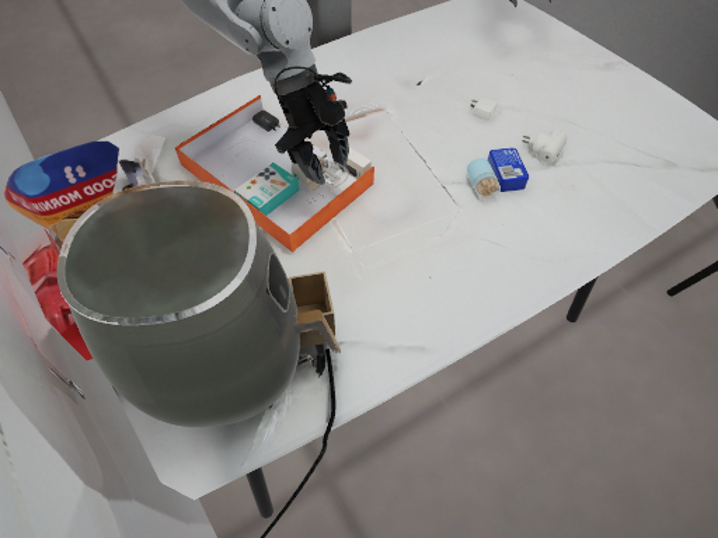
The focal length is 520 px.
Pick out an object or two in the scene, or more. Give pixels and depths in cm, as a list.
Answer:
- white plug (554, 140): 101.7 cm
- dark grey container (147, 317): 50.5 cm

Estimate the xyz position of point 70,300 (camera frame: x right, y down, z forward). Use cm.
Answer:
(-28.4, 3.1, 51.5)

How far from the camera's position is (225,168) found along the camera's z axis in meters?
1.03

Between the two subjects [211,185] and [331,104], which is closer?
[211,185]

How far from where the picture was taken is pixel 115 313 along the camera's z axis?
51.1 centimetres

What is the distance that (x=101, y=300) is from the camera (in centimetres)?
51.9

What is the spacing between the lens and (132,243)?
56.0cm

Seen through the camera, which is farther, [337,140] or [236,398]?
[337,140]

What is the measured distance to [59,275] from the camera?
53.3cm

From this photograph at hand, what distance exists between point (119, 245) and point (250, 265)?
5.70 inches

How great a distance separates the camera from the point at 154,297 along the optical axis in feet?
1.71

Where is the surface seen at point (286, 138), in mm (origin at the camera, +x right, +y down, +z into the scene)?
(-113, -204, 816)

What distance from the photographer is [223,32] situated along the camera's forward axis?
75.1 cm

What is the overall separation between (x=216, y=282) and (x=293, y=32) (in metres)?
0.40

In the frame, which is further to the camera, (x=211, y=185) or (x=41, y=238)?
(x=41, y=238)

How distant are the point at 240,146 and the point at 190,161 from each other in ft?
0.40

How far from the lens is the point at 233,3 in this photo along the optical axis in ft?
2.47

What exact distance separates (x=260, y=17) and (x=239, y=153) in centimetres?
37.4
